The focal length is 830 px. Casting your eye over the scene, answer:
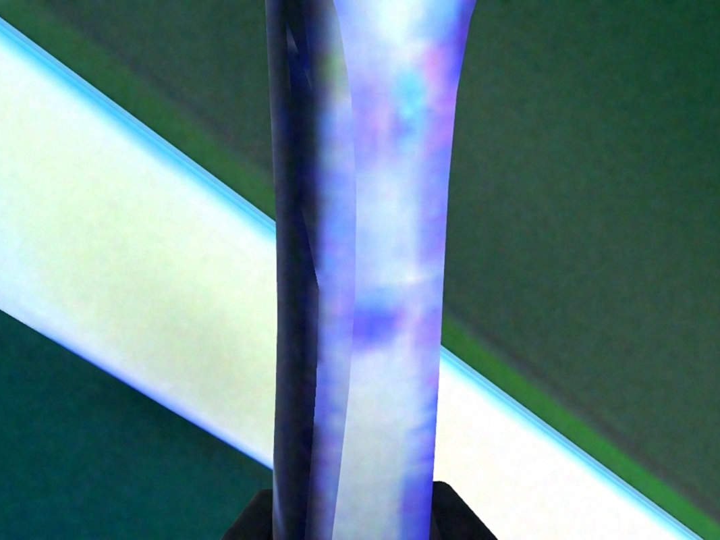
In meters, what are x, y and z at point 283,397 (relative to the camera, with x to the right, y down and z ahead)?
(-0.007, 0.012, 0.077)

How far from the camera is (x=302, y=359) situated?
7.1 cm

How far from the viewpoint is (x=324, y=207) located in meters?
0.064

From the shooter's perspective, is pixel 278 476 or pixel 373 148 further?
pixel 278 476

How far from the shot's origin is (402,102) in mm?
61

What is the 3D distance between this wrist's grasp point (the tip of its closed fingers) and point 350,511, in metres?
0.041

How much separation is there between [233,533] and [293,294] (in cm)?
3.9

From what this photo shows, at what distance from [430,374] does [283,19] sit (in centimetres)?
3.2

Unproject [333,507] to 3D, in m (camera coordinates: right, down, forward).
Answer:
(-0.002, 0.022, 0.077)

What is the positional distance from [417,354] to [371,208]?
0.047 feet

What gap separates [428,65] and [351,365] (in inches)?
1.00

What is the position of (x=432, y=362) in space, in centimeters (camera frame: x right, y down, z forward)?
(0.6, 0.8, 7.2)

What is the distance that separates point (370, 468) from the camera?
75 millimetres

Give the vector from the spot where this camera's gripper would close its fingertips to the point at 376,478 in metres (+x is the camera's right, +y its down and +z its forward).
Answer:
(0.002, -0.016, -0.040)

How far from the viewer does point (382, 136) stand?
0.061m

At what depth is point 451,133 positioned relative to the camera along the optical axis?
0.208 ft

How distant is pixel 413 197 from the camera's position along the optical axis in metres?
0.064

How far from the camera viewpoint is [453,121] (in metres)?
0.063

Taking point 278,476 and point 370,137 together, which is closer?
point 370,137

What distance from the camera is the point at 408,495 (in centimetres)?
7.7
